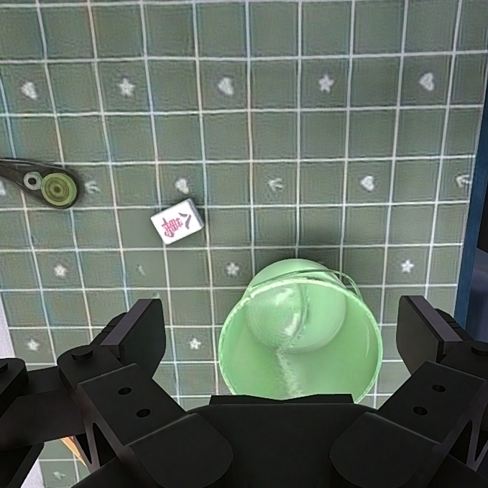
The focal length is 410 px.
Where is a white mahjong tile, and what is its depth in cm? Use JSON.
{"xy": [169, 221], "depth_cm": 42.6}
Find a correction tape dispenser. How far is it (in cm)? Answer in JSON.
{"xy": [53, 193], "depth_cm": 42.4}
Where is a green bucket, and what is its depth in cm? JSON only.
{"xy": [299, 354], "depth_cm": 49.3}
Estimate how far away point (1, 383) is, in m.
0.09
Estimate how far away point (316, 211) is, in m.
0.44
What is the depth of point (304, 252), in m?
0.46
